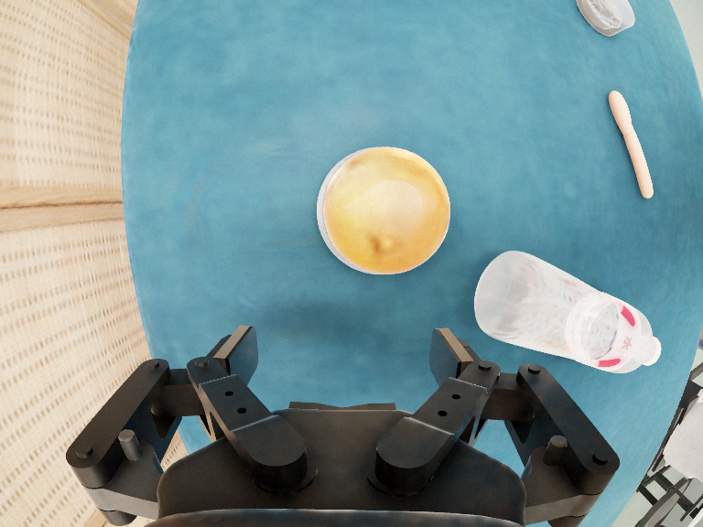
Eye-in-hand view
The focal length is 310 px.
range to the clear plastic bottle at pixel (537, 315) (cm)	16
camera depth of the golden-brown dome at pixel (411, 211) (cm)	16
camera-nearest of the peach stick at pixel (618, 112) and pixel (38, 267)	peach stick at pixel (618, 112)
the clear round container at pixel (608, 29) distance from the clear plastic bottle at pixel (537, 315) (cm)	30
